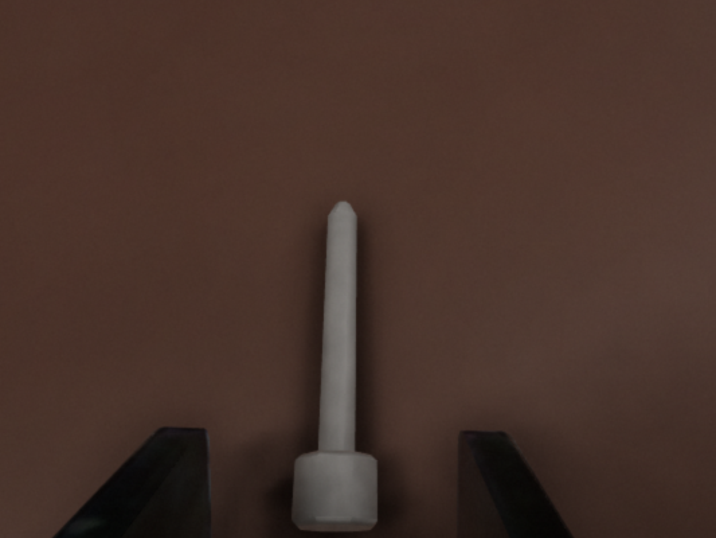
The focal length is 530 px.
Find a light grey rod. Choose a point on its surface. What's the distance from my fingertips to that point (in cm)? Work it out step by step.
Where the fingertips would meet: pixel (339, 497), depth ≈ 7.9 cm
Light grey rod: pixel (331, 494), depth ≈ 7.8 cm
Forward = object depth - fingertip depth = 7.8 - 7.9 = -0.1 cm
Right of the fingertips ≈ -0.1 cm
Down from the fingertips ≈ -0.1 cm
Total distance = √(forward² + right² + down²) = √((-0.1)² + (-0.1)² + (-0.1)²) = 0.2 cm
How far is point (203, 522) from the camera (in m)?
0.076
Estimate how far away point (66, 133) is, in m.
0.126
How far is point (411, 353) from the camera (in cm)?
10.2
